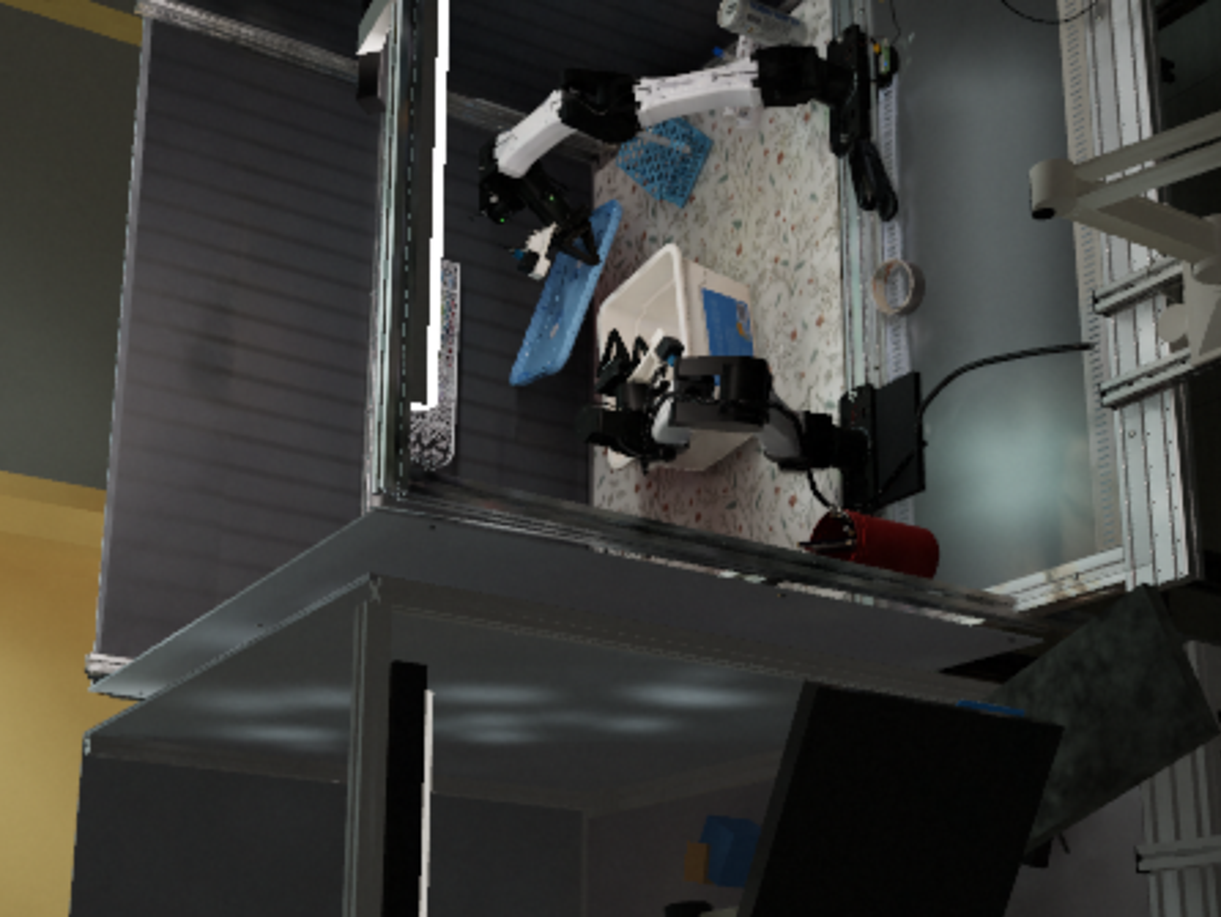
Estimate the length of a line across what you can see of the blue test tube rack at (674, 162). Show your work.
True span ≈ 14.4 cm
Edges: (644, 188), (692, 124)
Span in pixels = √((692 - 644)² + (188 - 124)²) = 80 px
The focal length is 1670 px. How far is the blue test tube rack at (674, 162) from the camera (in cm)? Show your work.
Distance = focal length × true span / span in pixels = 1670 × 14.4 / 80 = 300.6 cm
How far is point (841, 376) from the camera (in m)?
2.583
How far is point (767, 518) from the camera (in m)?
2.697
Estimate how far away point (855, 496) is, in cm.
248.1
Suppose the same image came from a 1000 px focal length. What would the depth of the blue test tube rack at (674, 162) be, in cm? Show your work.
Distance = focal length × true span / span in pixels = 1000 × 14.4 / 80 = 180.0 cm
